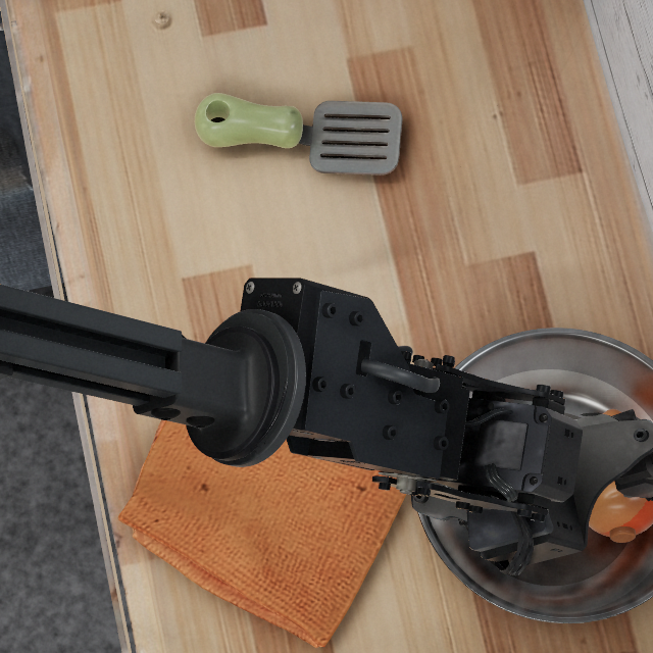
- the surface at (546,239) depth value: 94 centimetres
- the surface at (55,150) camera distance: 95 centimetres
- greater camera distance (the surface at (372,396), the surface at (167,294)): the surface at (167,294)
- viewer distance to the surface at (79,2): 97 centimetres
